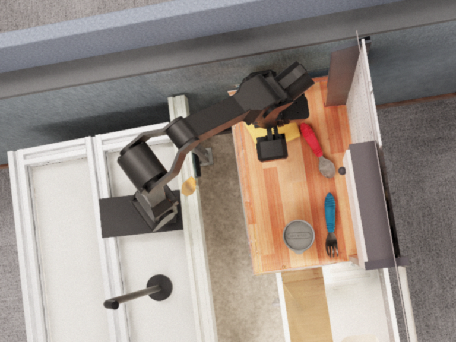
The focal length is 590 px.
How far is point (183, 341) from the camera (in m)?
1.325
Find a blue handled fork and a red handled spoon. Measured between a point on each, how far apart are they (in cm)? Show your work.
Blue handled fork: at (328, 210), depth ~ 125.7 cm
Red handled spoon: at (328, 170), depth ~ 127.1 cm
Gap in the image plane ~ 8.7 cm
Depth gap = 127.1 - 125.7 = 1.4 cm
Total distance = sqrt(gap in the image plane**2 + depth gap**2) = sqrt(8.7**2 + 1.4**2) = 8.8 cm
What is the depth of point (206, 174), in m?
1.859
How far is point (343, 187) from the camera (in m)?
1.275
